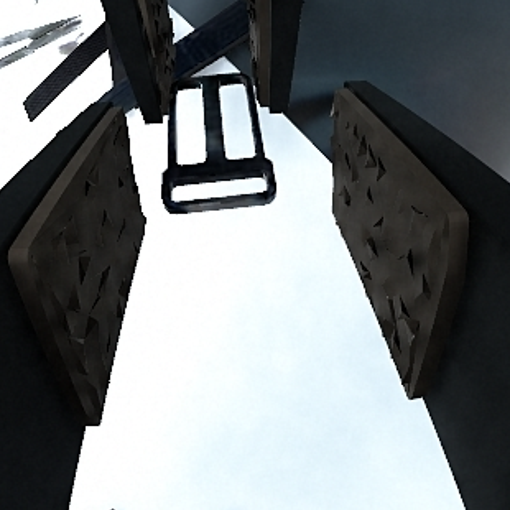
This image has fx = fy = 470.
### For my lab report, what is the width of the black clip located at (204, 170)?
0.02 metres

